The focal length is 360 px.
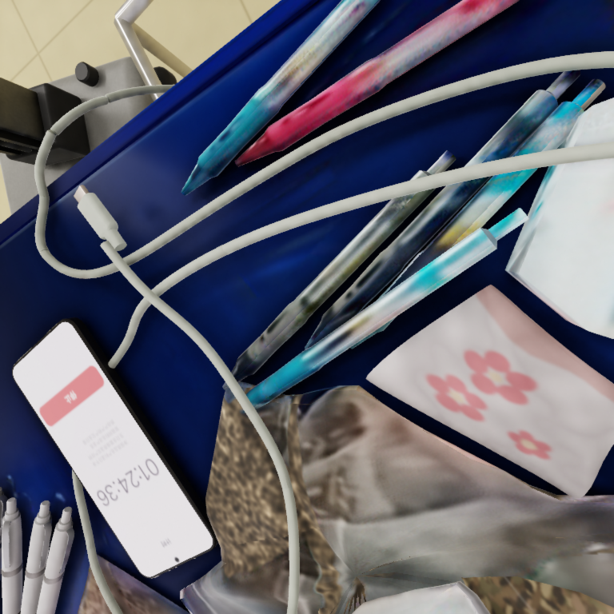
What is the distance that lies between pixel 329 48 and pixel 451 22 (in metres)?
0.046

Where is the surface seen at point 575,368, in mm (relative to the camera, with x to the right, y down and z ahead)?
(98, 23, 131)

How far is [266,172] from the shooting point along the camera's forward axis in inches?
6.00

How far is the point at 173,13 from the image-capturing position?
3.058ft

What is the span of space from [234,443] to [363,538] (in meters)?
0.074

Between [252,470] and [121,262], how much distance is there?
0.390ft

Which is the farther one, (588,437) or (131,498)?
(131,498)

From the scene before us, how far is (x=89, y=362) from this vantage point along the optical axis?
0.208 metres

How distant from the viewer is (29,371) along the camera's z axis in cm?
22.2

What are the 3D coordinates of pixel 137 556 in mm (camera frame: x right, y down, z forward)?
(-104, 153, 222)

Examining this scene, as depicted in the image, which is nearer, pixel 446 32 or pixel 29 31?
pixel 446 32

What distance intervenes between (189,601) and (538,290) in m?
0.256

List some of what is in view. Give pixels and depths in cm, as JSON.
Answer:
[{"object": "white charging cable", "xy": [109, 227], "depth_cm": 17.0}, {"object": "pink tissue pack", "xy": [479, 377], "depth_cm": 13.7}, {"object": "pink pen", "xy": [362, 83], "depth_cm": 14.4}, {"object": "phone", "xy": [151, 504], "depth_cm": 21.2}, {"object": "teal pen", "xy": [400, 302], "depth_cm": 13.9}]

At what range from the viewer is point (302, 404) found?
167 mm

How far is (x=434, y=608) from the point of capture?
11.4cm

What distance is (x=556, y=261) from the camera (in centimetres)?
12.6

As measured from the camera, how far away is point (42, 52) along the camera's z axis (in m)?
1.059
